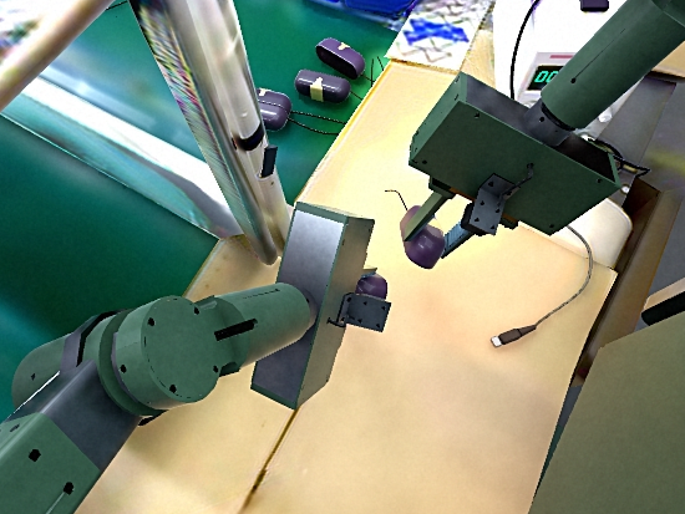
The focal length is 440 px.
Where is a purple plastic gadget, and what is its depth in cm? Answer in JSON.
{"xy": [324, 84], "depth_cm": 75.7}
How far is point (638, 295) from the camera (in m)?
1.043
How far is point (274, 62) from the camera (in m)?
0.835
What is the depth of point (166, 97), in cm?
83.0
